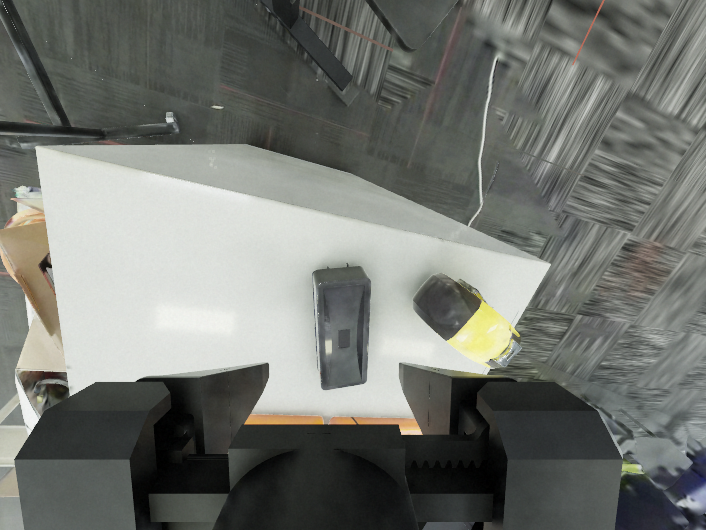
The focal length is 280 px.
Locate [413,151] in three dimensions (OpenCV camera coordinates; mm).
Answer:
(276, -516, 1292)

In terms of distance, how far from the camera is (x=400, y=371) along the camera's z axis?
17.4cm

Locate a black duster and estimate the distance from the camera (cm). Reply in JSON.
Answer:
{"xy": [343, 357], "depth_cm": 26.3}

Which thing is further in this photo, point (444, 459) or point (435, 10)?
point (435, 10)

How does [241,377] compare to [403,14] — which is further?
[403,14]

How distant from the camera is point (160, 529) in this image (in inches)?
3.47

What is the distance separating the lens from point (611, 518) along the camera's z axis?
0.081 meters

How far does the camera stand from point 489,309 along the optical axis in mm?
219

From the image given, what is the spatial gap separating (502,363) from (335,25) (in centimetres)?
128.1

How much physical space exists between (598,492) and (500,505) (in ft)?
0.092

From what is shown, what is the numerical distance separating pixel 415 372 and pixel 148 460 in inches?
4.59

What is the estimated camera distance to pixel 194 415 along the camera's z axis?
10.8cm

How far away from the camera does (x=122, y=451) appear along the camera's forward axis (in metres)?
0.077

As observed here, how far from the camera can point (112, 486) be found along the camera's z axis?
0.076m

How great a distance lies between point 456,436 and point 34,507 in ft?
0.430

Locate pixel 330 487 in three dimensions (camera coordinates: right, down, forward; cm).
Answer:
(-0.5, 5.1, 6.1)

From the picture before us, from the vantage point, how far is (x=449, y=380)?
0.365 ft

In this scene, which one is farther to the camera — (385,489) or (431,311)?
(431,311)
